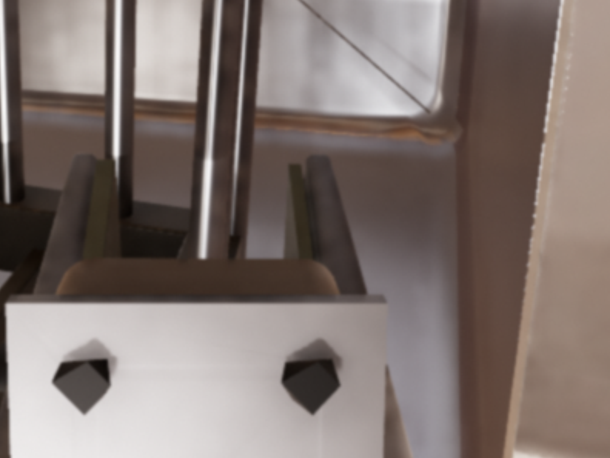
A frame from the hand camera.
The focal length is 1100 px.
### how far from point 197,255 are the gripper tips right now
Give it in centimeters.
3.3 cm

